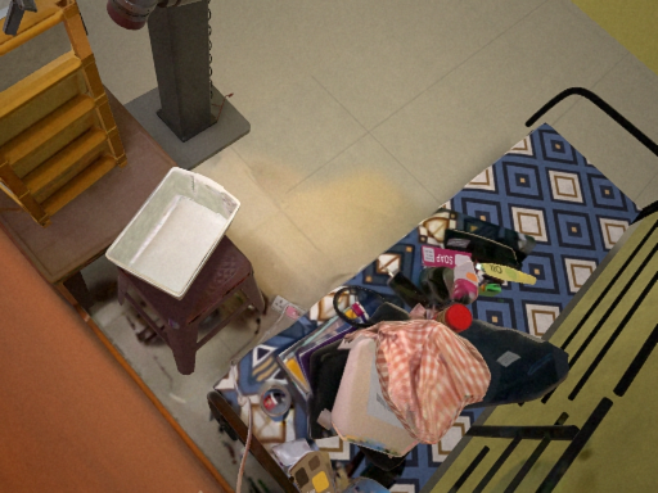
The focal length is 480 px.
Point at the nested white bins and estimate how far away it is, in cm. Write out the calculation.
Location: (163, 231)
Opposite edges: (141, 277), (207, 177)
Span in the image = √((207 - 141)² + (277 - 177)²) = 120 px
Real span ≈ 35.7 cm
Distance from the camera = focal length · real span / span in the image = 480 · 35.7 / 120 = 142.8 cm
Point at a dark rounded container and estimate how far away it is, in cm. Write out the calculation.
Location: (431, 281)
Opposite edges: (424, 293), (450, 268)
Span in the image = √((450 - 424)² + (293 - 268)²) = 36 px
Real span ≈ 13.0 cm
Distance from the camera = focal length · real span / span in the image = 480 · 13.0 / 36 = 173.3 cm
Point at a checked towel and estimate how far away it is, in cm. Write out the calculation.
Location: (435, 363)
Opposite edges: (393, 321), (458, 414)
Span in the image = √((458 - 393)² + (414 - 321)²) = 113 px
Real span ≈ 31.3 cm
Distance from the camera = focal length · real span / span in the image = 480 · 31.3 / 113 = 133.0 cm
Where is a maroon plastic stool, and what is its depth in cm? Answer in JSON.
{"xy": [181, 334], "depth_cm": 147.5}
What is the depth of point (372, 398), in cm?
132.9
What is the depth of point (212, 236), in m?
1.52
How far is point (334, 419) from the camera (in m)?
1.31
